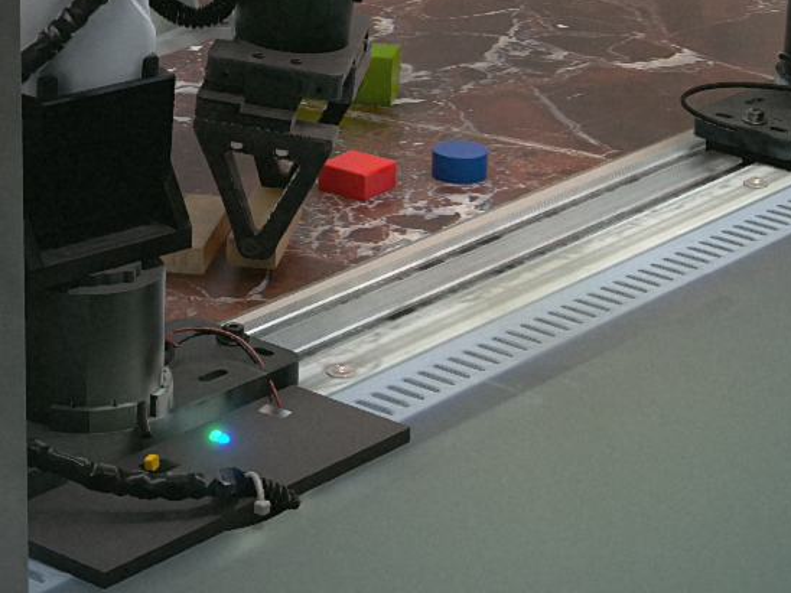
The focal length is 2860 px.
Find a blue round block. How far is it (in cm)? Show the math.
Position in the image: (452, 169)
Edges: (431, 162), (487, 162)
Span in pixels = 487 - 431 = 56 px
Actual span ≈ 3.0 cm
Depth = focal length · actual span / span in pixels = 2860 · 3.0 / 56 = 153.2 cm
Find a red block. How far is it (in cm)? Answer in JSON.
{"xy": [348, 181], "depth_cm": 149.6}
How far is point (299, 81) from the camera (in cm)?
133.2
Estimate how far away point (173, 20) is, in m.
1.349
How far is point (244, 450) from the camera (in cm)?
116.9
